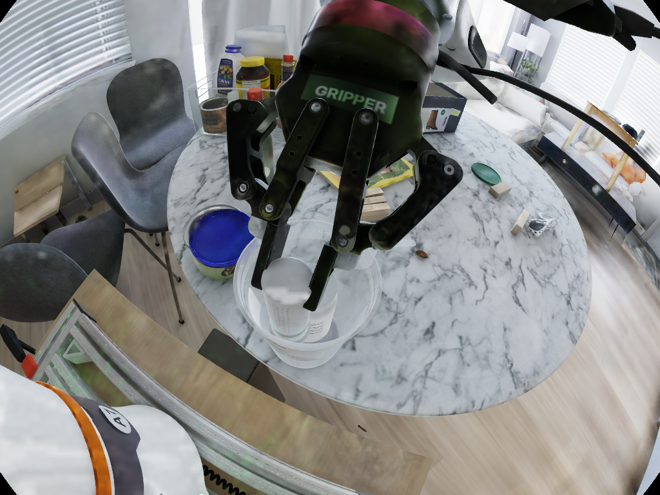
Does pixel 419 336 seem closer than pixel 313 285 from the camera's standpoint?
No

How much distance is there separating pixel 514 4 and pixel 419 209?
0.360 ft

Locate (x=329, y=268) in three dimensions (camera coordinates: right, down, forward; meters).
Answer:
(0.000, 0.011, 0.139)

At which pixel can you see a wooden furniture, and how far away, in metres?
(28, 200), 0.920 metres

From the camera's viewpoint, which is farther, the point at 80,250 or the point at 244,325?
the point at 80,250

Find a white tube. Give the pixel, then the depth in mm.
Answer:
(285,296), 137 mm

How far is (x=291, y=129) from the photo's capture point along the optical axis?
0.133 meters

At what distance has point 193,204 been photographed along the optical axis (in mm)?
431

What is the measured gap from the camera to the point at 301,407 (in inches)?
34.88

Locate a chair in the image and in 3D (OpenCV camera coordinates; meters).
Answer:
[135, 187], at (-0.753, -0.231, 0.865)

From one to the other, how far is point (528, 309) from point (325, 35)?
46.7 centimetres

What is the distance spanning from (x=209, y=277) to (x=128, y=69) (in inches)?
54.93

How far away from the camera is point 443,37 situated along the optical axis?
12.6cm

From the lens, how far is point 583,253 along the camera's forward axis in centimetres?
46.7

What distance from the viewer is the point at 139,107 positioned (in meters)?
1.085

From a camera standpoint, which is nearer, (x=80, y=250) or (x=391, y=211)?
(x=391, y=211)

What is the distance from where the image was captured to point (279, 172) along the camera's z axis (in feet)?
0.438

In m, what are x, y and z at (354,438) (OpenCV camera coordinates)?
(0.028, 0.223, 0.267)

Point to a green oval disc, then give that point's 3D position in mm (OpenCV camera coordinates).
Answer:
(490, 178), at (388, -165, 571)

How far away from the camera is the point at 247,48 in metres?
0.521

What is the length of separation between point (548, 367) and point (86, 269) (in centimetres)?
117.6
